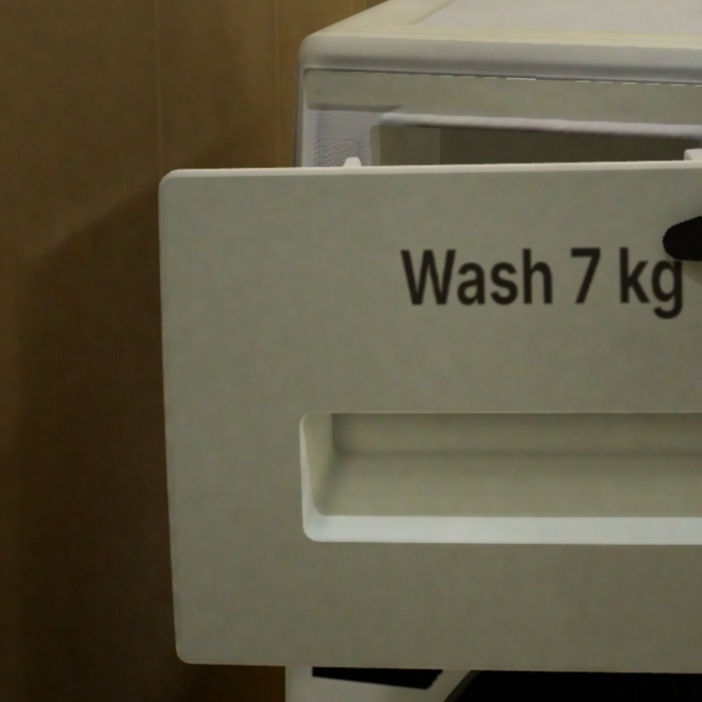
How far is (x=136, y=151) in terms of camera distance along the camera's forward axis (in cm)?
96.6

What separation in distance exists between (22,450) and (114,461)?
0.452 feet

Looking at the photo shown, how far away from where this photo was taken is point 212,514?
44.4 cm

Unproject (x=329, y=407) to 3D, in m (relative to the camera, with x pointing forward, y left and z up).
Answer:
(0.437, 0.005, -0.014)

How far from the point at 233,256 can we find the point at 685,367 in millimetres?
112

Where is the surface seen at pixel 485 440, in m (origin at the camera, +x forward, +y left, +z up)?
(0.461, -0.035, -0.023)

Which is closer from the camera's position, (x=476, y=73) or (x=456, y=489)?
(x=456, y=489)

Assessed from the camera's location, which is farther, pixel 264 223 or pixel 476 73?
pixel 476 73

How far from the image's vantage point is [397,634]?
44.2 centimetres

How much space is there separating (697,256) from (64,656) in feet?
1.78

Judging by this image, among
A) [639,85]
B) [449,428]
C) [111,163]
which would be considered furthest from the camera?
[111,163]

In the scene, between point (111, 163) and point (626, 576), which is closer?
point (626, 576)

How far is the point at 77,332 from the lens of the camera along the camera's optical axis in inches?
34.77

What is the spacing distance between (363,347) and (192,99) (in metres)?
0.66

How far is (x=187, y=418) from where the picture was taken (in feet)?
1.45

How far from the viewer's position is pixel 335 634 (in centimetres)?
44.5

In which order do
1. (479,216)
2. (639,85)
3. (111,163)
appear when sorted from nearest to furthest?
1. (479,216)
2. (639,85)
3. (111,163)

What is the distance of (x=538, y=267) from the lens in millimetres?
427

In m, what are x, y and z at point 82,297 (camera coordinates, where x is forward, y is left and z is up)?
(0.888, 0.133, 0.026)

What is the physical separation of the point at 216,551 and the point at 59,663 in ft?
1.50

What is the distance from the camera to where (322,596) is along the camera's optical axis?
44.3 centimetres

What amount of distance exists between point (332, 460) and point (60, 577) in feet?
1.44

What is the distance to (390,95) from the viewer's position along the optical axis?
2.371 feet
